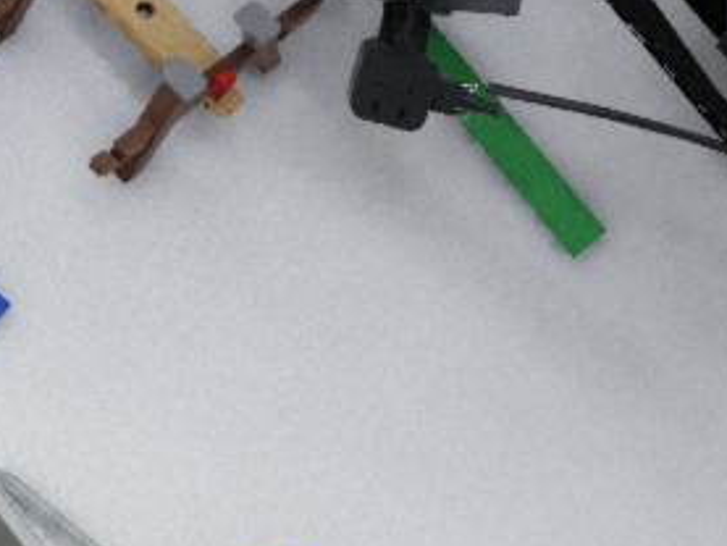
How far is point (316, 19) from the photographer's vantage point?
1.30m

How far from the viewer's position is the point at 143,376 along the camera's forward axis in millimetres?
1177

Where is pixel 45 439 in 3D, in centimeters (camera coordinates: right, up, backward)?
(-18.6, -9.7, -114.7)

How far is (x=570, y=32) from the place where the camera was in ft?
4.42

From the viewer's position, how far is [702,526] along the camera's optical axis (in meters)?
1.24

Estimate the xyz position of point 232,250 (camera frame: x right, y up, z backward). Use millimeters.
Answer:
(-82, 14, -1221)

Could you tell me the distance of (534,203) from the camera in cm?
128.2

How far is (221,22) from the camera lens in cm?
127.6

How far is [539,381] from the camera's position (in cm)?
124.5

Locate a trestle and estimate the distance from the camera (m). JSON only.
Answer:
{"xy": [135, 153], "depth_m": 1.187}

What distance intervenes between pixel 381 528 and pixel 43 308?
9.56 inches

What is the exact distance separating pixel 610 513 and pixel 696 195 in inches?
9.33

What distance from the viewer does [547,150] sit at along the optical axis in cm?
130.7
